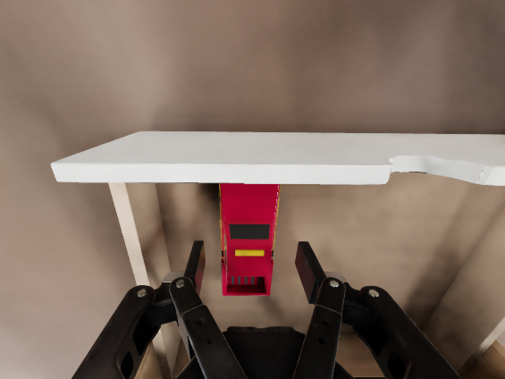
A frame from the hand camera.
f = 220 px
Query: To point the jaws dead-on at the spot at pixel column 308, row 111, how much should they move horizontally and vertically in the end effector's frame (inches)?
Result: To line the gripper up with the spot at pixel column 308, row 111 in its own frame, it should move 1.9 inches right and 3.5 inches up.
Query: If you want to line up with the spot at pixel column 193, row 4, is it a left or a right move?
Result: It's left for the spot at pixel column 193, row 4.
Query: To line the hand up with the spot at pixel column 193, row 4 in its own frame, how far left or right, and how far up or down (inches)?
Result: The sideways and vertical offset from the gripper's axis to the spot at pixel column 193, row 4 is 1.6 inches left and 6.0 inches up.
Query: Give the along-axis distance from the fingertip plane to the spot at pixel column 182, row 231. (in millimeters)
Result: Approximately 36 millimeters.
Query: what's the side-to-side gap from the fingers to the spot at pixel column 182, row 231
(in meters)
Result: My estimate is 0.060 meters left.
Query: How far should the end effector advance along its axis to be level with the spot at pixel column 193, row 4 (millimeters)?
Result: About 65 millimeters, forward only.
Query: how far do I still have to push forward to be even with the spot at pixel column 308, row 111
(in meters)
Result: Estimated 0.064 meters.
